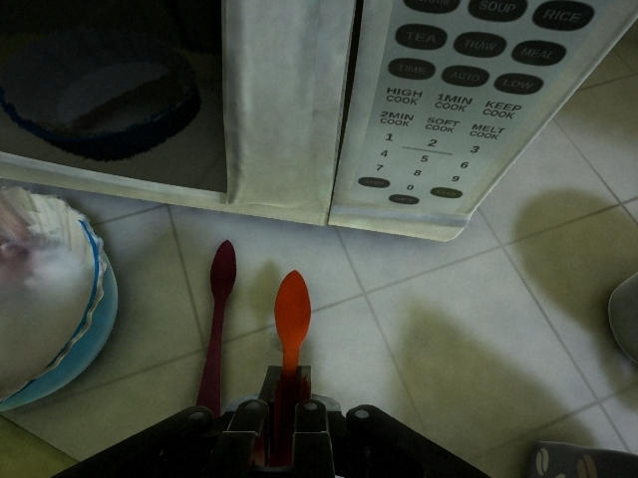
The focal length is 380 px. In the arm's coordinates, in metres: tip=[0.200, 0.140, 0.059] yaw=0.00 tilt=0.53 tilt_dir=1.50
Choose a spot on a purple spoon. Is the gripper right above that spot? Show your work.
Purple spoon: at (213, 361)
Spot straight below the gripper: (292, 389)
Offset right in the image ≈ -0.047 m
Offset up in the image ≈ 0.015 m
Image right, in the arm's axes = (cos(yaw), sin(yaw)) = (cos(0.00), sin(0.00)) = (1.000, 0.000)
Image up, in the arm's axes = (-sin(yaw), cos(yaw)) = (0.000, 1.000)
Move = offset right × image right + offset up × image up = -0.047 × (1.000, 0.000) + 0.015 × (0.000, 1.000) = (-0.047, 0.015) m
New position = tip + move = (0.200, 0.140) + (-0.047, 0.015) = (0.153, 0.155) m
Length of the move = √((-0.047)² + 0.015²) = 0.049 m
Lined up (within 0.02 m)? 0.049 ≥ 0.02, so no
